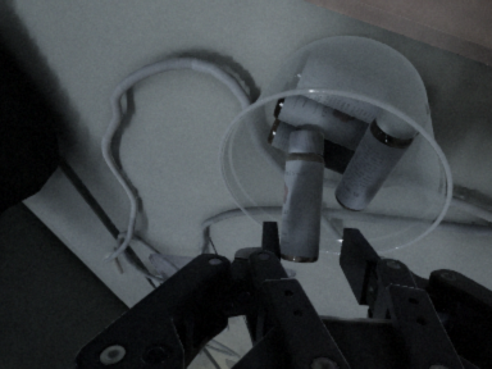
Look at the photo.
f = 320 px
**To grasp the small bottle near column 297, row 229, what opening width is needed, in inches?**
It measures about 0.9in.

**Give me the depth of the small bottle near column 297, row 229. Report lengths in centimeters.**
Roughly 18.2cm.

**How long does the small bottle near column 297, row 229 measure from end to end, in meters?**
0.077m, roughly.

